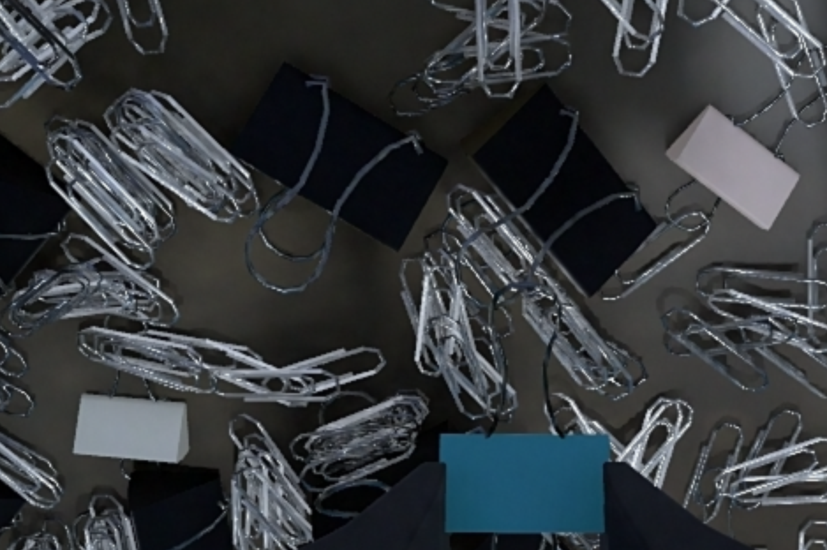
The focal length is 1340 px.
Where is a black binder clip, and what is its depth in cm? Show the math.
Location: (371, 157)
Edges: (234, 144), (402, 244)
Apparent span = sqrt((402 - 234)^2 + (244 - 144)^2) = 196 px
Actual span: about 3.2 cm
Distance = focal length * actual span / apparent span = 1340 * 3.2 / 196 = 21.9 cm
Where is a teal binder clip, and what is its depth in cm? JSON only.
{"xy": [484, 468], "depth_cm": 15.7}
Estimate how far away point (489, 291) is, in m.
0.240
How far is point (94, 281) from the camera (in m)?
0.237
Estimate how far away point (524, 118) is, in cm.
21.8
